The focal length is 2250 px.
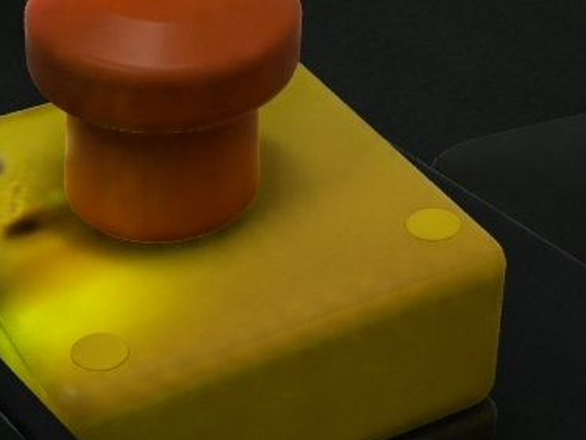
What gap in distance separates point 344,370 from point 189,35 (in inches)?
2.07

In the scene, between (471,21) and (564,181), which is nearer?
(564,181)

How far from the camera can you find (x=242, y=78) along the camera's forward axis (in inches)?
11.79

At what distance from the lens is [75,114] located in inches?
11.88

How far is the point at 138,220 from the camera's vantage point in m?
0.315

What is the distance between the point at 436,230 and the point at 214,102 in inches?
1.67

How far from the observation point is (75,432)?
293 mm

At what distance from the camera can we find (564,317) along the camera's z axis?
0.398 meters

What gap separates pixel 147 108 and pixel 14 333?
0.118ft

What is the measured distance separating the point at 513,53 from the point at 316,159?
88.0cm

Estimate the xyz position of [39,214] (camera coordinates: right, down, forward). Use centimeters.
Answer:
(-3.7, -0.1, 32.6)

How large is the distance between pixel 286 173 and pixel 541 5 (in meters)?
0.927

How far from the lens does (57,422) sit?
0.825 feet

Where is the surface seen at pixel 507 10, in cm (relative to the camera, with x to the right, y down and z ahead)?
(11.8, -11.6, 124.3)

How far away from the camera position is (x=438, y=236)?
32.1 cm

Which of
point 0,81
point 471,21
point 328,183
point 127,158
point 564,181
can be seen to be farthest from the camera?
point 471,21

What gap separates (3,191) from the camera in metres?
0.331

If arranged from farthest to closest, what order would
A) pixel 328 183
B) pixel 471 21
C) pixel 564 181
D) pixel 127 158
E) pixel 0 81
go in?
pixel 471 21 > pixel 564 181 > pixel 0 81 > pixel 328 183 > pixel 127 158

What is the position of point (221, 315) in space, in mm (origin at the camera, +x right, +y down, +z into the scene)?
(-10, 13, 306)

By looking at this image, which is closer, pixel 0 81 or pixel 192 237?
pixel 192 237

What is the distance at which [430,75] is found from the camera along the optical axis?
118.8 cm
